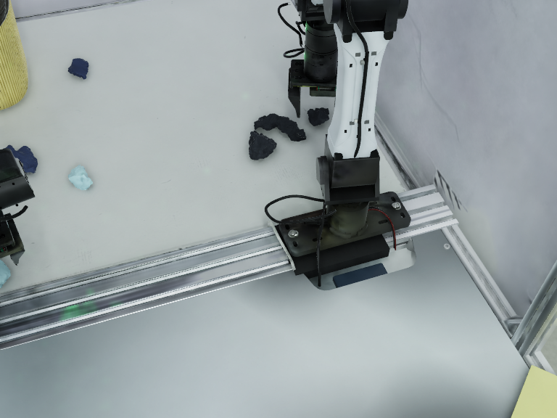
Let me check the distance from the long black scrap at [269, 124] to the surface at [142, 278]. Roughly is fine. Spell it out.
Thirty-eight centimetres.
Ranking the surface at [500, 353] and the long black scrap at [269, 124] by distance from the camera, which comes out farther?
The long black scrap at [269, 124].
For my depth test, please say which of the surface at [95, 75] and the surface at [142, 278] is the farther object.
The surface at [95, 75].
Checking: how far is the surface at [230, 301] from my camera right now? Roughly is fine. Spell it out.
Ninety-six centimetres.
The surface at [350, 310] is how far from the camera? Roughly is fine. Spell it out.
Ninety-six centimetres.
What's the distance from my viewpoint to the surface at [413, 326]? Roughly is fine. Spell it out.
Ninety-four centimetres.
